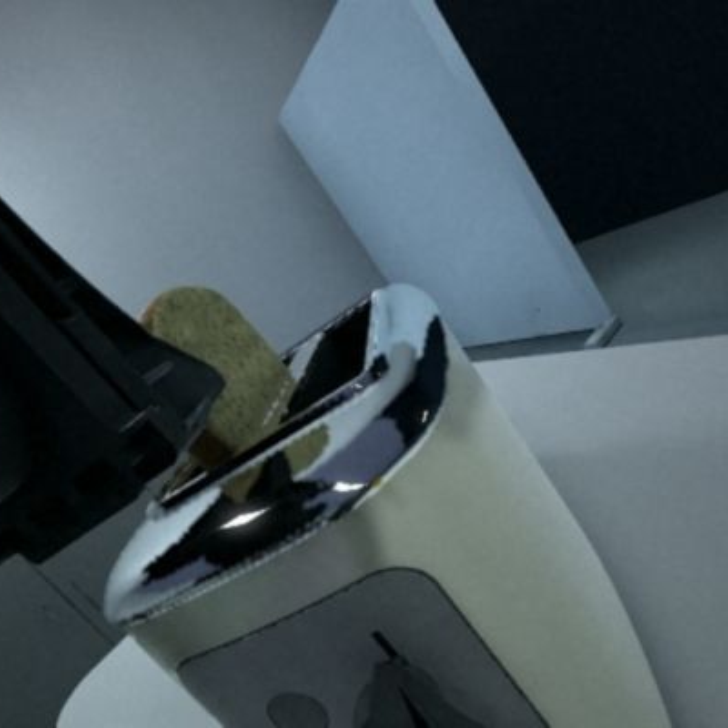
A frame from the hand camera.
- sideways alignment to the point at <596, 668>: 2.7 inches right
- sideways and up-down fingertip shift to the point at <17, 230>: 4.1 inches left, 3.9 inches up
- in-plane offset from the gripper axis to the point at <102, 410>: 2.7 inches left, 2.3 inches up
- the point at <17, 230> depth: 5.0 inches
- fingertips to the point at <596, 668> along approach axis: 0.9 inches
